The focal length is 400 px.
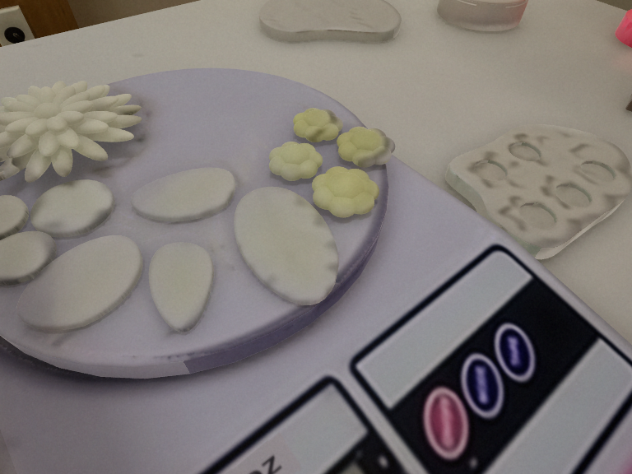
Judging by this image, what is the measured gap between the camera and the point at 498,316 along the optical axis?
12.0cm

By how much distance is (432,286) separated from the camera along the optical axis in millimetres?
123

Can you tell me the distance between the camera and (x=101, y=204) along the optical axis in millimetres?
123

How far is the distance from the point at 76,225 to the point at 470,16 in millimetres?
300

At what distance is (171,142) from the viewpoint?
0.149 m

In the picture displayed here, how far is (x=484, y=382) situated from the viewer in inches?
4.28

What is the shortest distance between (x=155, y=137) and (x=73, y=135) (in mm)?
28

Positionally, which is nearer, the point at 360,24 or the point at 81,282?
the point at 81,282

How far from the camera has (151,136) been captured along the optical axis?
5.95 inches

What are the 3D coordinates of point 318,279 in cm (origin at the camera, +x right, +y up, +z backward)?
(0.1, -1.1, -10.7)

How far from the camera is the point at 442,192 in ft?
0.495

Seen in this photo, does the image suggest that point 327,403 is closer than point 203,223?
Yes

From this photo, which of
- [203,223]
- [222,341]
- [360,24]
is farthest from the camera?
[360,24]

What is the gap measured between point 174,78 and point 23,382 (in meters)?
0.133

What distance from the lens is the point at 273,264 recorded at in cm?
11.0

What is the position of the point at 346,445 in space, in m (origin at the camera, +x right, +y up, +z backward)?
(0.007, -0.051, -0.097)

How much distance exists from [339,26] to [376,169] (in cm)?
18.7
